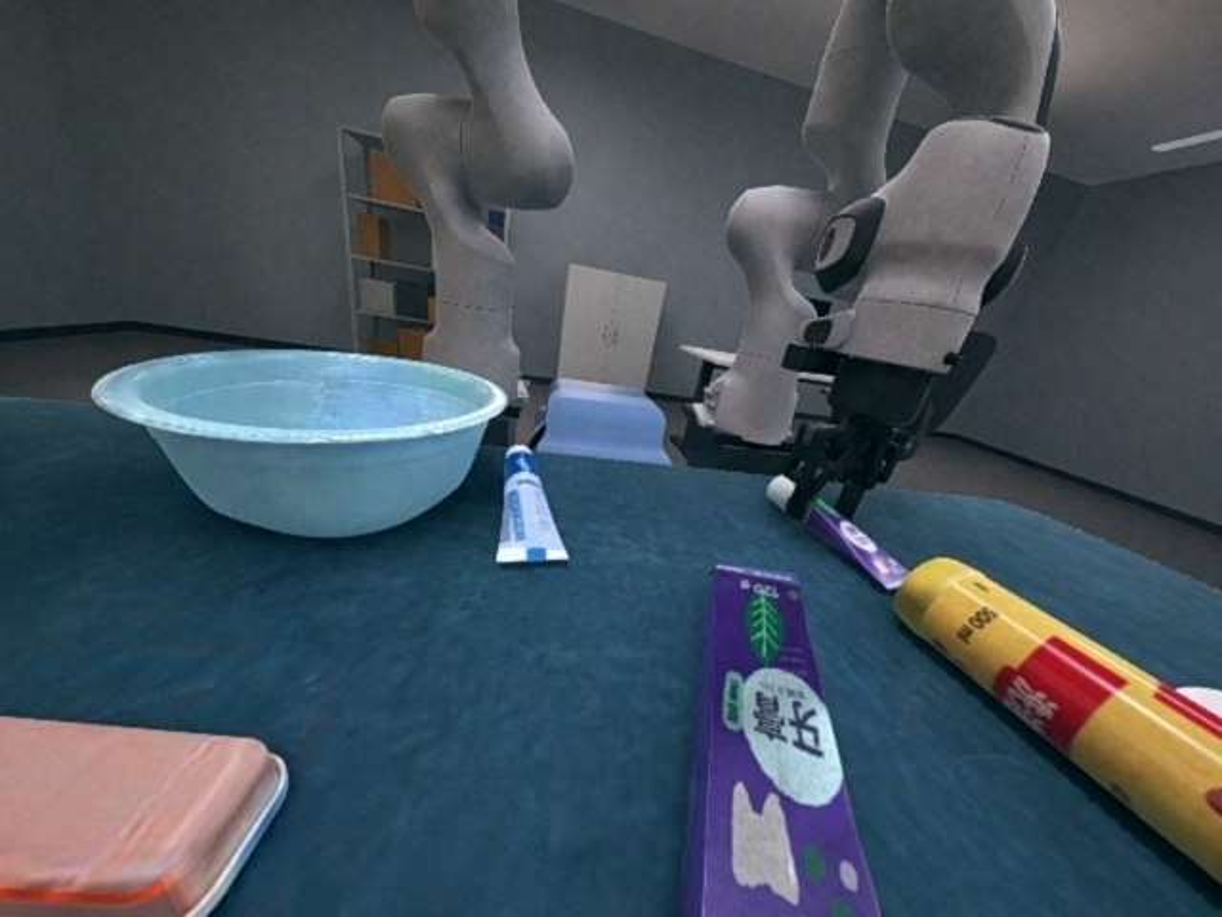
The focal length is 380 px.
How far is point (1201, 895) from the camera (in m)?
0.167
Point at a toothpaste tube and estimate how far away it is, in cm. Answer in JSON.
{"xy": [886, 564], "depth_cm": 35.5}
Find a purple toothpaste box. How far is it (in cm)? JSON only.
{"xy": [760, 648], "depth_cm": 20.7}
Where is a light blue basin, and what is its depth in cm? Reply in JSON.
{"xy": [308, 426], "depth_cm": 39.5}
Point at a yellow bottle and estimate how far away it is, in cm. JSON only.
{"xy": [1125, 749], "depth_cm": 18.4}
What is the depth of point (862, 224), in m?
0.342
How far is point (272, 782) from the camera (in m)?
0.140
